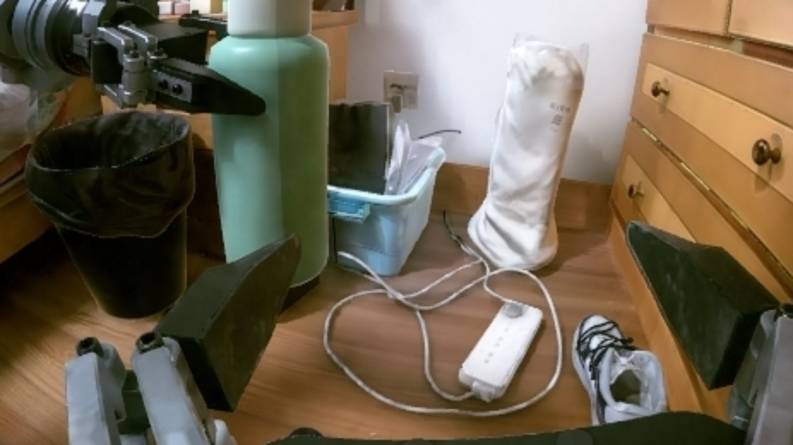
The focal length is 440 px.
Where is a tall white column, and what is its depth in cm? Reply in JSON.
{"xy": [536, 74], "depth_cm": 71.3}
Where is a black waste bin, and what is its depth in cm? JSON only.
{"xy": [83, 178], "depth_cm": 46.5}
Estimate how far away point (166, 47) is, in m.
0.215
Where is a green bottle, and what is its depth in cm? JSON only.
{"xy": [271, 165], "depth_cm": 20.4}
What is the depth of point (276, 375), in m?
0.570
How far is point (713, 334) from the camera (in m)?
0.072
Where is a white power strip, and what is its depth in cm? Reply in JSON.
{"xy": [485, 370], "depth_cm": 57.7}
